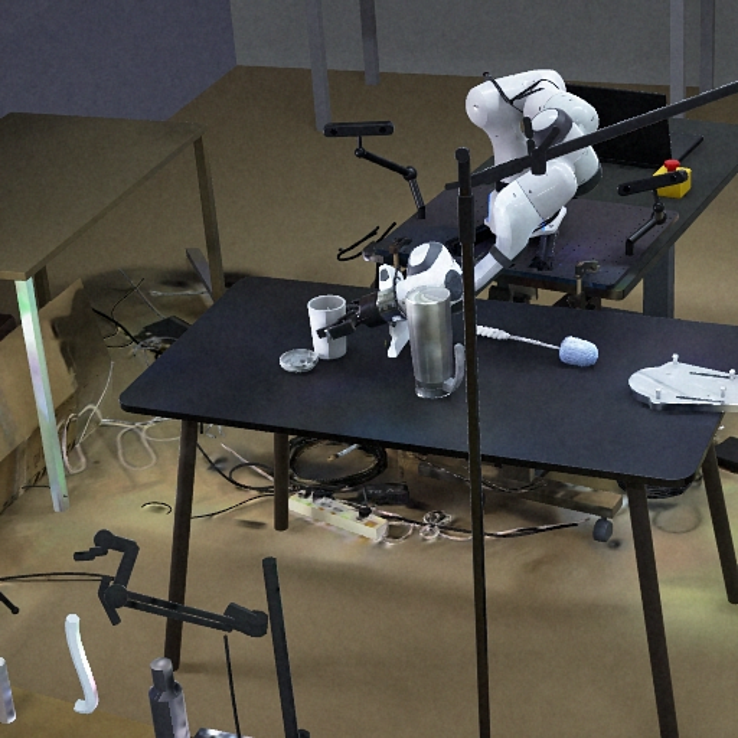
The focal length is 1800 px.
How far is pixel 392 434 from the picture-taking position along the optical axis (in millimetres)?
3758

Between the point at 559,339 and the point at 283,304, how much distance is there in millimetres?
700

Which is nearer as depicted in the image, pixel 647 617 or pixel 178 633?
pixel 647 617

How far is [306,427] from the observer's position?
3.812m

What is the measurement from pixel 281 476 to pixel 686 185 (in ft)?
4.264

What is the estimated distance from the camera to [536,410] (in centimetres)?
380.5

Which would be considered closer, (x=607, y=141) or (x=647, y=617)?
(x=647, y=617)

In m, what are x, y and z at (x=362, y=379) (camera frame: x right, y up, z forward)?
(-0.014, -0.024, 3.984)

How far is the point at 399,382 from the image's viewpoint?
3959mm

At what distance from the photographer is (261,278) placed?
450.0 cm

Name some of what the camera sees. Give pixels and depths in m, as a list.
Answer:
- silver metal container (430, 381): 3.863 m
- metal mounting plate (691, 388): 3.796 m
- white mug (335, 306): 4.095 m
- plastic lid (289, 362): 4.080 m

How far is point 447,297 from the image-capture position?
379.0cm

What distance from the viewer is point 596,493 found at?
4679 mm

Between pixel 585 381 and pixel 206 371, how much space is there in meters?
0.854

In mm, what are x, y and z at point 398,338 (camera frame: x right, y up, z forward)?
(65, 69, 3986)

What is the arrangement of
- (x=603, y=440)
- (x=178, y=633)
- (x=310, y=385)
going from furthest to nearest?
(x=178, y=633), (x=310, y=385), (x=603, y=440)

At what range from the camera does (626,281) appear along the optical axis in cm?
424.9

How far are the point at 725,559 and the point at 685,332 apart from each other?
60.4 cm
